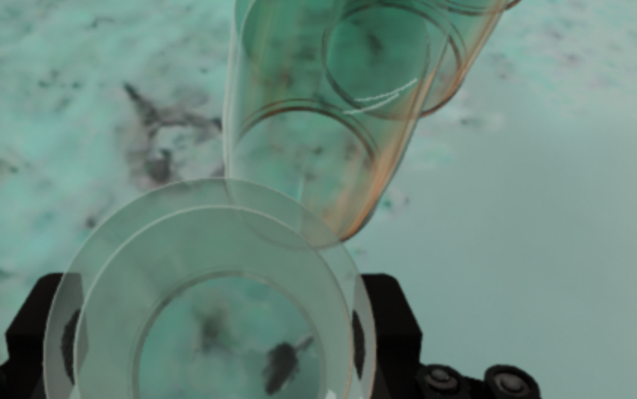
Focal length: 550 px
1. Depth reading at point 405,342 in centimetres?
9.9 cm
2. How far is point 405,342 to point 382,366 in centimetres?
0.6 cm
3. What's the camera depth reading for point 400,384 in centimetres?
9.3 cm
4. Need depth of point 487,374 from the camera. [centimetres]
9.2 cm
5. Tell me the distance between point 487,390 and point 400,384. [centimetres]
1.2 cm
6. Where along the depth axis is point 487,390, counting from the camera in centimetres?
9.1 cm
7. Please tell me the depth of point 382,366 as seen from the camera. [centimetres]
9.6 cm
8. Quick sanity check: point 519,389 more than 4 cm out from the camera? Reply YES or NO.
YES
